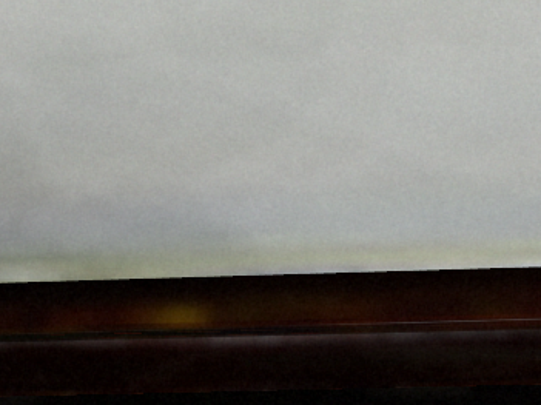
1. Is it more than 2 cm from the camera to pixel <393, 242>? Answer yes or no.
Yes
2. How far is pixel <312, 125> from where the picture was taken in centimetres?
3.1 cm
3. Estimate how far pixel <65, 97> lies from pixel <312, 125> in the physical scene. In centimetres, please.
0.9 cm
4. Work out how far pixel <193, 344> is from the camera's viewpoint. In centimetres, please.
4.3 cm
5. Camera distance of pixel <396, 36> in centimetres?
2.7 cm
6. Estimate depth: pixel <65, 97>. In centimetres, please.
3.0 cm
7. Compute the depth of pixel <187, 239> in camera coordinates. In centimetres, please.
3.8 cm
